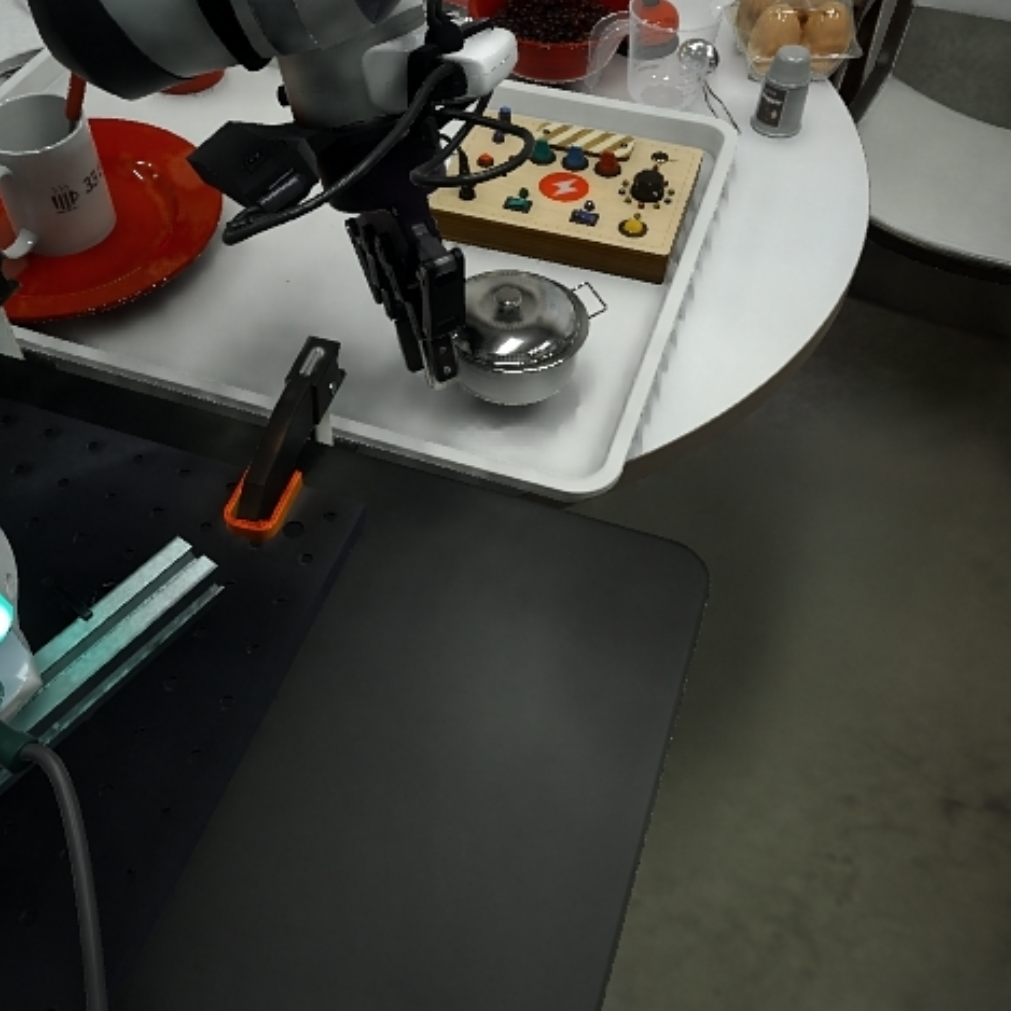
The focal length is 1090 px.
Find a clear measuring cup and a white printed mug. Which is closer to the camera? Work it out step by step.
Clear measuring cup: at (660, 59), depth ≈ 94.8 cm
White printed mug: at (50, 201), depth ≈ 82.8 cm
Compare the depths: 82.8 < 94.8
Closer to the camera: white printed mug
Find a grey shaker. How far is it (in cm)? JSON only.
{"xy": [787, 78], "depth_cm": 93.1}
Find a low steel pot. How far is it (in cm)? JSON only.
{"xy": [529, 384], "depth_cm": 71.0}
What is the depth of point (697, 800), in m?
1.347
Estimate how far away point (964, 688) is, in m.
1.440
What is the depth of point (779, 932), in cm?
124.5
